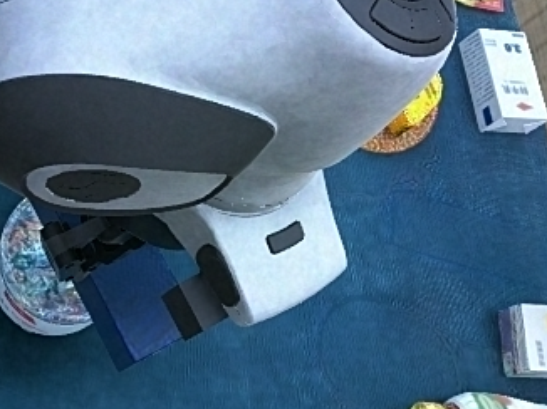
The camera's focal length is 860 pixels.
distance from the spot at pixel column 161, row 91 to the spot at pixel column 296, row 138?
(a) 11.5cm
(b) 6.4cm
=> b
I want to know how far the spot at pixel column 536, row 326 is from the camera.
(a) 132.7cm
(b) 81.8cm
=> b
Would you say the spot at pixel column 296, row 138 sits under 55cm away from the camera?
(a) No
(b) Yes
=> b
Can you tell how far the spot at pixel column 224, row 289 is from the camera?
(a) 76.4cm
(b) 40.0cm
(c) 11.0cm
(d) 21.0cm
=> b
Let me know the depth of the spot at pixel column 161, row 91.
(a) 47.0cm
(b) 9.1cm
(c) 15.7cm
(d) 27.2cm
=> d
